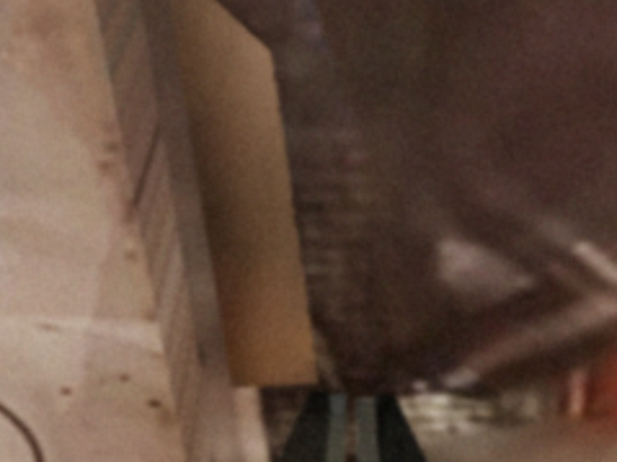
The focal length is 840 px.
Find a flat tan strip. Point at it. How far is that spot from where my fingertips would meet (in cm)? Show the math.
Where the fingertips would meet: at (350, 422), depth ≈ 12.2 cm
Flat tan strip: at (249, 169), depth ≈ 9.4 cm
Forward = object depth - fingertip depth = 9.4 - 12.2 = -2.8 cm
Right of the fingertips ≈ -1.1 cm
Down from the fingertips ≈ -3.8 cm
Distance = √(forward² + right² + down²) = √((-2.8)² + (-1.1)² + (-3.8)²) = 4.8 cm
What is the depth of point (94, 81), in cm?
7.4
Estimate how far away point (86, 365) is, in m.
0.096
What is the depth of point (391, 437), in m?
0.106
